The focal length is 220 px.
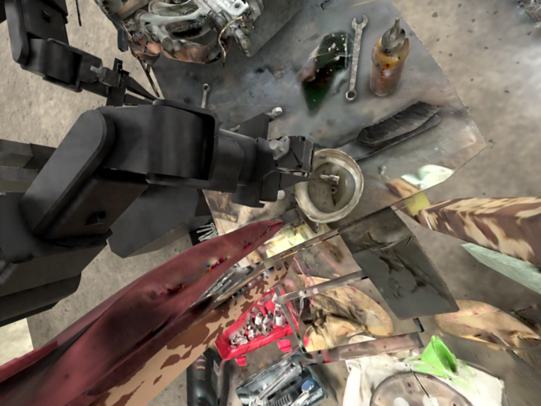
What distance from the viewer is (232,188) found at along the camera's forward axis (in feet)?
0.719

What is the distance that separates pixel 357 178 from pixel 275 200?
0.161 metres

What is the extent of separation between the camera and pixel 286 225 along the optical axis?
444mm

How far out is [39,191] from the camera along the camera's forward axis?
0.709 ft

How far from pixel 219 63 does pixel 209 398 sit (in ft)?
4.503

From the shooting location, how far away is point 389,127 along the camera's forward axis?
36.2 centimetres

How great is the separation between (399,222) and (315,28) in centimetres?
41.2

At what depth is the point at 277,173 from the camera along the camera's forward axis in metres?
0.241

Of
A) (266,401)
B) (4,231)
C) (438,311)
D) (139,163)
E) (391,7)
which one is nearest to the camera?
(139,163)

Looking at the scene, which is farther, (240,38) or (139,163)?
(240,38)

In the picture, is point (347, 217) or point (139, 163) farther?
point (347, 217)

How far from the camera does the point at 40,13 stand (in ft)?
1.427

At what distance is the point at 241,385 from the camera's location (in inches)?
40.33

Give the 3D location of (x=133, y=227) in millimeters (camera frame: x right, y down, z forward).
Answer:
(-645, 116, 1019)

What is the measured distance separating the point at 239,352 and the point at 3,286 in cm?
101.4

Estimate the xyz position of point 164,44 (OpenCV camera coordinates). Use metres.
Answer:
(-0.204, -0.306, 0.418)

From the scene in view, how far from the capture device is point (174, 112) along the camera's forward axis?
0.604 ft
